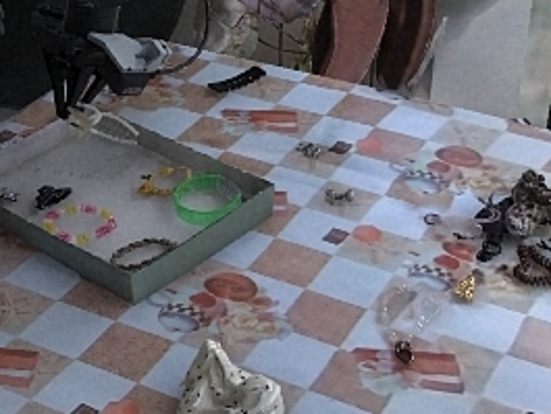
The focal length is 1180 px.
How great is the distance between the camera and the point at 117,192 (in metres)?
1.290

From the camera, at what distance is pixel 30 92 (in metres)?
2.078

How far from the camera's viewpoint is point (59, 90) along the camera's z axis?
132.2 cm

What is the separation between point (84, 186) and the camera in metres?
1.303

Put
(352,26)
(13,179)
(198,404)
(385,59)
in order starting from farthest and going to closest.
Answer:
(385,59) → (352,26) → (13,179) → (198,404)

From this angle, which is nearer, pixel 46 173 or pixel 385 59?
pixel 46 173

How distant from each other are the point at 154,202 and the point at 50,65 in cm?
19.9

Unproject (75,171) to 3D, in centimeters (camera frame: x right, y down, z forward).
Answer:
(-22.6, -4.0, 132.8)

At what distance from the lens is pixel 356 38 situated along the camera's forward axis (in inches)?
70.45

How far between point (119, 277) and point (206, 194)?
0.191m

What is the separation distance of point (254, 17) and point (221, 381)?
3.532 feet

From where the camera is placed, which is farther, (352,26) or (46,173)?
(352,26)

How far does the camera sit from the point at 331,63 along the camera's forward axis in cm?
181.2

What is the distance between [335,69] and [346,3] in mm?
110

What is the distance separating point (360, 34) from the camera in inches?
70.29

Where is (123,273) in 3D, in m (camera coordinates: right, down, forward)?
(-0.144, 0.063, 1.118)

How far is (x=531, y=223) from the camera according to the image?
1.215 m
